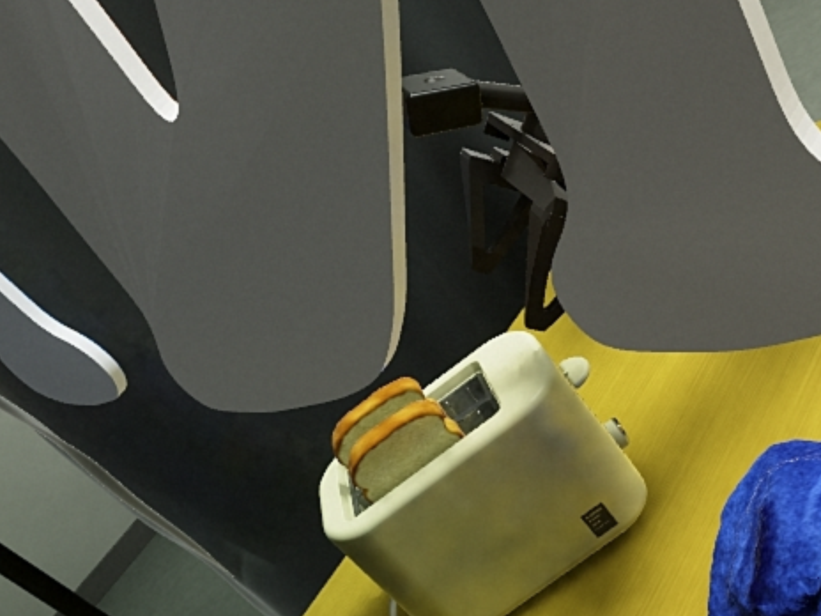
Estimate the actual length of the toast slice seen at (397, 434).
Options: 0.042 m | 0.083 m
Answer: 0.083 m
